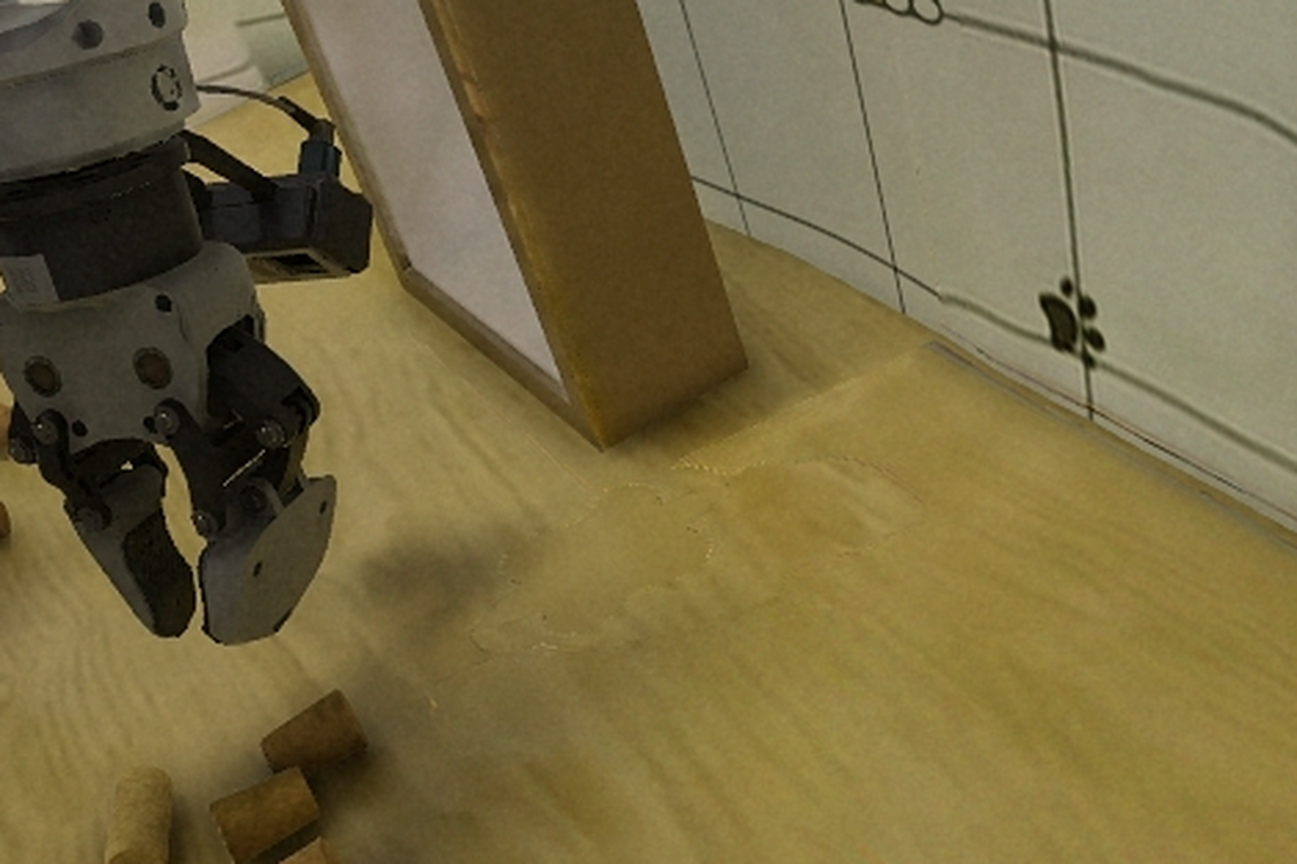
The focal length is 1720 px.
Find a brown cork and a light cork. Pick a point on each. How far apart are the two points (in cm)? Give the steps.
Brown cork: at (271, 799), depth ~ 55.1 cm
Light cork: at (139, 862), depth ~ 55.3 cm
Gap across the image ~ 4.7 cm
Depth gap = 55.3 - 55.1 = 0.2 cm
Straight-line distance = sqrt(gap across the image**2 + depth gap**2) = sqrt(4.7**2 + 0.2**2) = 4.7 cm
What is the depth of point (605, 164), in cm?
65.3
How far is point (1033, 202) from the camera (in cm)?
60.3
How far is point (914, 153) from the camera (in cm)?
65.8
